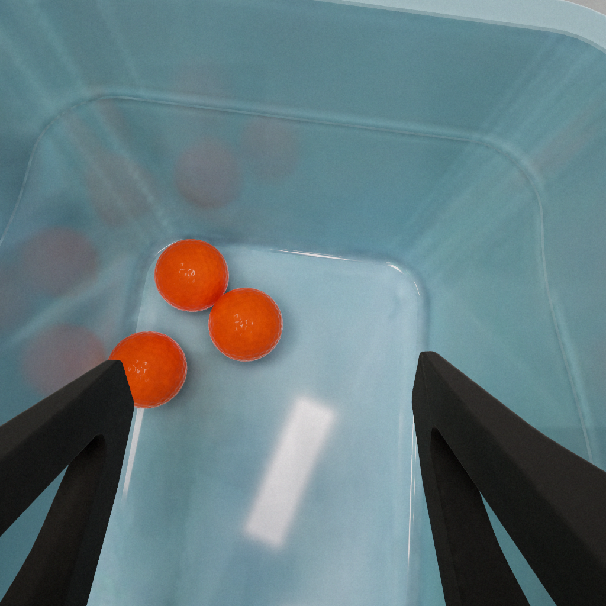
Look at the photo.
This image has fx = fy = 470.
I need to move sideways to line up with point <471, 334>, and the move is nine centimetres right.
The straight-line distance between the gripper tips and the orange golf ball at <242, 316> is sixteen centimetres.
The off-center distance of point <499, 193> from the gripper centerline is nine centimetres right.
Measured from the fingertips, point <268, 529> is twenty centimetres away.
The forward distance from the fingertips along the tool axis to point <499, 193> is thirteen centimetres.
